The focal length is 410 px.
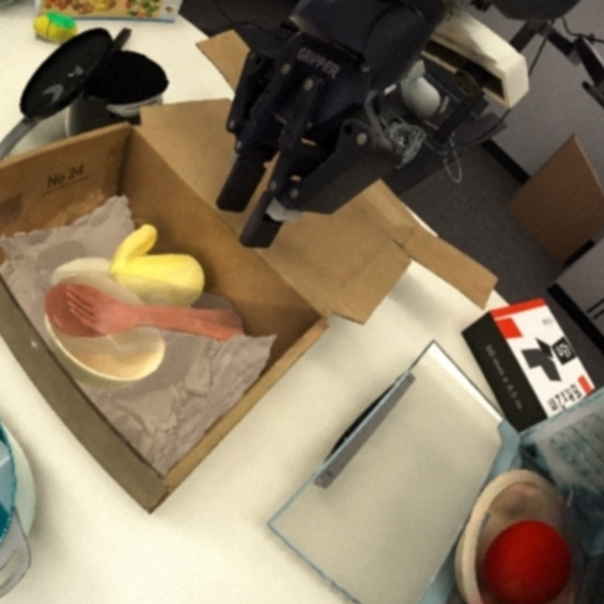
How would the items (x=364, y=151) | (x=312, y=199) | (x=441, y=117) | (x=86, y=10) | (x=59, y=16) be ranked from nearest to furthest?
(x=364, y=151)
(x=312, y=199)
(x=59, y=16)
(x=86, y=10)
(x=441, y=117)

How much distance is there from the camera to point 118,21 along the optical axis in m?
0.588

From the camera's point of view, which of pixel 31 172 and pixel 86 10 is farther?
pixel 86 10

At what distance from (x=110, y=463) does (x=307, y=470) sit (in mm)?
165

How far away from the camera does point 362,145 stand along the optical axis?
0.570ft

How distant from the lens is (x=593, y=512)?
361 mm

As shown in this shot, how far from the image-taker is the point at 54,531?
22.3 centimetres

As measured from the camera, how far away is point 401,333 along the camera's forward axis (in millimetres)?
467

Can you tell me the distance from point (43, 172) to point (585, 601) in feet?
2.049

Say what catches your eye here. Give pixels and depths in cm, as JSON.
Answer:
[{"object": "red ball", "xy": [544, 568], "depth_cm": 22.9}, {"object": "black round pan lid", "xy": [76, 73], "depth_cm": 33.4}]

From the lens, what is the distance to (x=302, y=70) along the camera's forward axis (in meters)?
0.203

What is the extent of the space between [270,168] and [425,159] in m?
0.622

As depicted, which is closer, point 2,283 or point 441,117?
point 2,283

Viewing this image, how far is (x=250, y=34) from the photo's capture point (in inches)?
34.55

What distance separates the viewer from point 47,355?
0.188 meters

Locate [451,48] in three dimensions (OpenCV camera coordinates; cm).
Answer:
(9.1, -16.2, 21.6)

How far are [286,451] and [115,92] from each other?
0.459 m

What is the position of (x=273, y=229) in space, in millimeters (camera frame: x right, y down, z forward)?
(-17, -43, 246)
